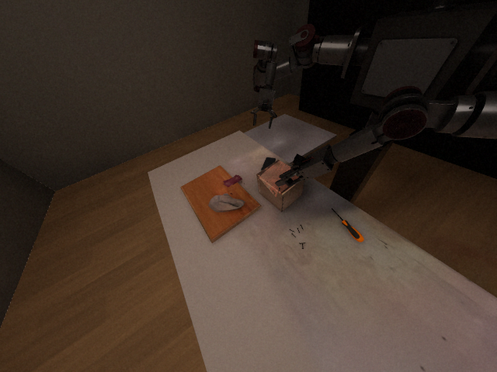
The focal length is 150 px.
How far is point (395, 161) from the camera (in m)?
1.706
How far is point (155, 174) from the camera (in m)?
1.076
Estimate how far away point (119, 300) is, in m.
1.169
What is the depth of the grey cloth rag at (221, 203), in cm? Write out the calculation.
Real size ≈ 16.7 cm
Opposite edges: (208, 206), (240, 199)
Size in the image = √((240 − 208)² + (206 − 199)²) = 33 px
Distance = focal length × real size / size in the image = 150 × 16.7 / 33 = 75.9 cm
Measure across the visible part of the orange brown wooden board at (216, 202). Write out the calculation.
Real size ≈ 28.9 cm
Opposite edges: (195, 215), (243, 187)
Size in the image = √((243 − 195)² + (215 − 187)²) = 56 px
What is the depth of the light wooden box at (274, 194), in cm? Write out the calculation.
Real size ≈ 20.9 cm
Opposite edges: (259, 193), (300, 196)
Size in the image = √((300 − 259)² + (196 − 193)²) = 41 px
Distance = focal length × real size / size in the image = 150 × 20.9 / 41 = 76.5 cm
